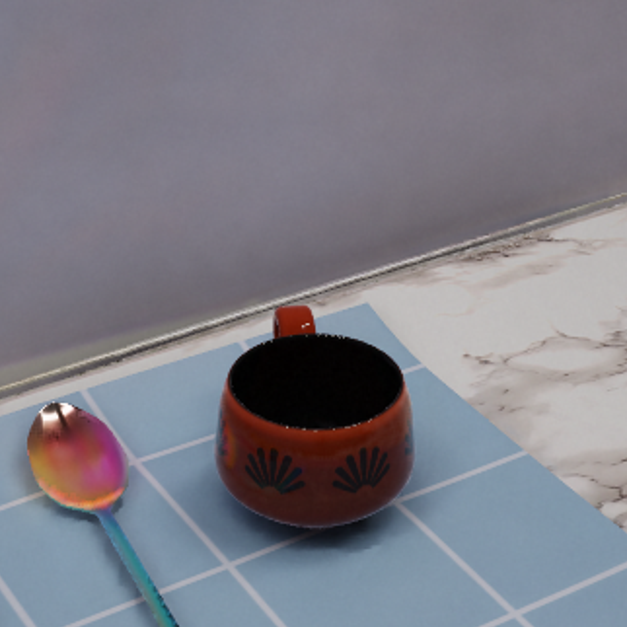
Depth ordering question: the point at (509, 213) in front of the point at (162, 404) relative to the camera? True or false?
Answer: False.
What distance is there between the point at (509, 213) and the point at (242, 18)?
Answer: Approximately 22.8 cm.
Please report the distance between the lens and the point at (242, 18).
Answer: Approximately 79.3 cm.
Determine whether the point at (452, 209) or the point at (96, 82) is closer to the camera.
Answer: The point at (96, 82).
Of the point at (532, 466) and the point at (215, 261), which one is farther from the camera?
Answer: The point at (215, 261).
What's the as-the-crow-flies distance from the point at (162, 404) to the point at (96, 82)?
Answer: Approximately 14.9 cm.
